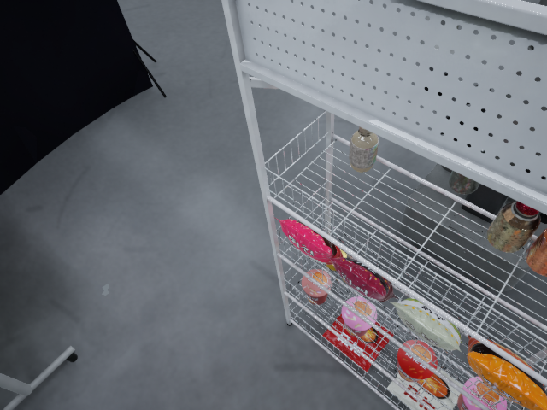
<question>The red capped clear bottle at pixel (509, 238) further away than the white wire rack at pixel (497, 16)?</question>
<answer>Yes.</answer>
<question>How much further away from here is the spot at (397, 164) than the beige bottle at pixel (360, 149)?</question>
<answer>Depth-wise, the spot at (397, 164) exceeds the beige bottle at pixel (360, 149) by 1.21 metres.</answer>
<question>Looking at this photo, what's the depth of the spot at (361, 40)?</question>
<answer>Measured from the camera, the spot at (361, 40) is 0.44 metres away.</answer>
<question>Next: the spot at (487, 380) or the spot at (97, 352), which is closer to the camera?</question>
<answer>For the spot at (487, 380) versus the spot at (97, 352), closer to the camera is the spot at (487, 380).</answer>
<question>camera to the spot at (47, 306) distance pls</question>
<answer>The spot at (47, 306) appears at a camera distance of 1.73 metres.</answer>
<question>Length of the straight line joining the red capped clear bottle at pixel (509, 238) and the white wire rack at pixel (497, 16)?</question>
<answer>A straight line from the red capped clear bottle at pixel (509, 238) to the white wire rack at pixel (497, 16) would be 0.52 metres long.</answer>
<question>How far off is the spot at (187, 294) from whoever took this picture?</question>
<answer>Looking through the camera, the spot at (187, 294) is about 1.70 metres away.</answer>
